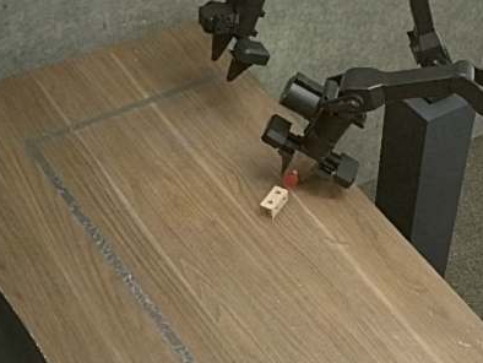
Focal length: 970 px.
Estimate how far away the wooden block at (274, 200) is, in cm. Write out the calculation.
Real span ≈ 6.6 cm
Endpoints: (263, 215), (284, 188)
Span in pixels = √((284 − 263)² + (215 − 188)²) = 34 px
Distance from the camera = focal length × real span ÷ span in pixels = 970 × 6.6 ÷ 34 = 188.3 cm
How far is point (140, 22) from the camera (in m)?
2.144
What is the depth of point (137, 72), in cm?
206.9
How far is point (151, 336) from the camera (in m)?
1.610
